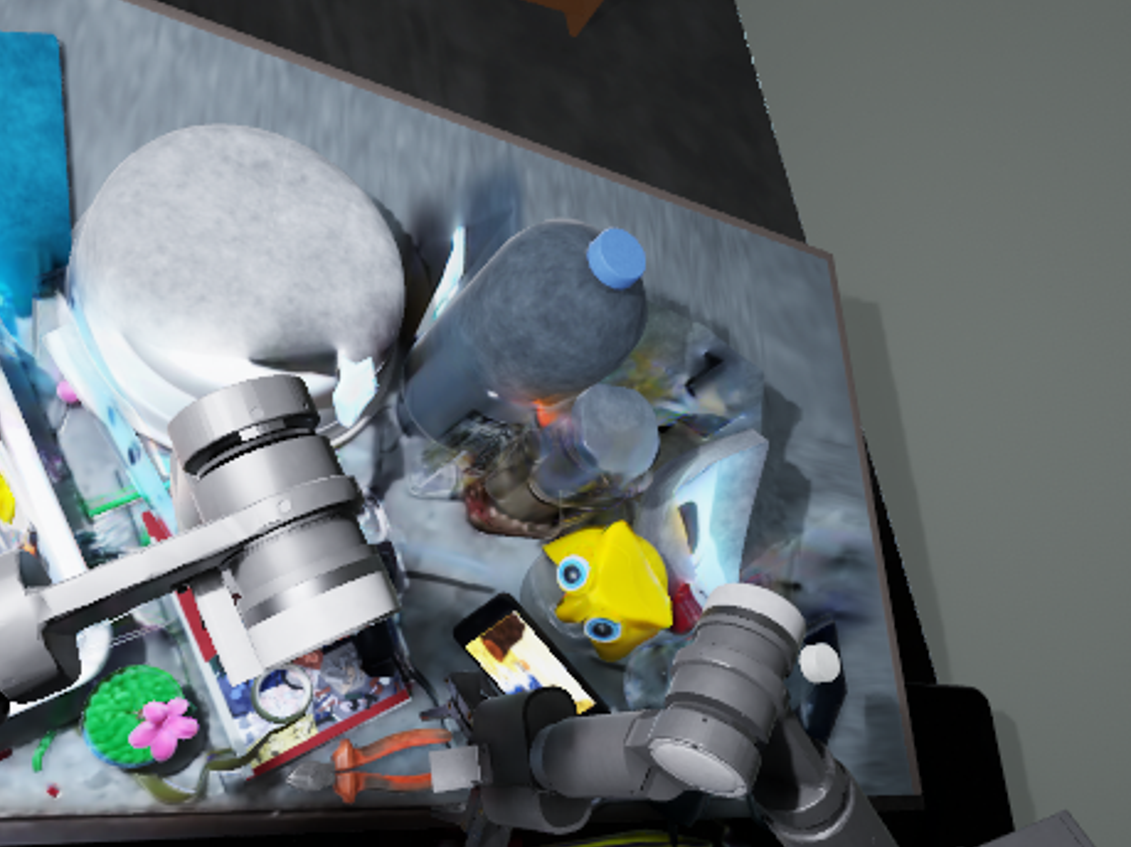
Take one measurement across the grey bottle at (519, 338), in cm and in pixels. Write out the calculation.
True size ~ 13.6 cm
Opposite edges: (467, 285), (572, 391)
Size in the image = sqrt((572 - 467)**2 + (391 - 285)**2) = 149 px
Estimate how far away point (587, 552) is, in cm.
77.8
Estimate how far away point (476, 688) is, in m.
0.67
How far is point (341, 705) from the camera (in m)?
0.77
